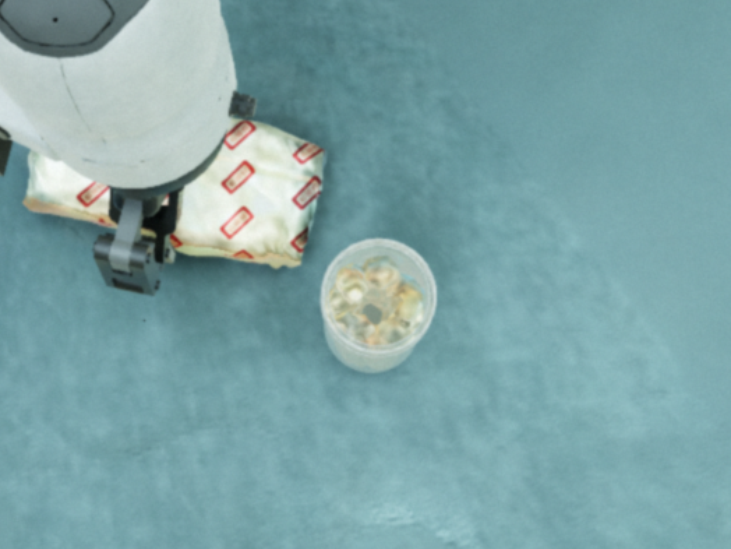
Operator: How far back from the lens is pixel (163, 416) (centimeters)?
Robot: Looks like 76.9 centimetres.
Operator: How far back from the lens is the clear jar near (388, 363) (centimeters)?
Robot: Looks like 73.2 centimetres.
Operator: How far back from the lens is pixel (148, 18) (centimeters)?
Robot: Looks like 44.2 centimetres.
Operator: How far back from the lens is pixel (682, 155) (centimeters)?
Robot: Looks like 80.0 centimetres.
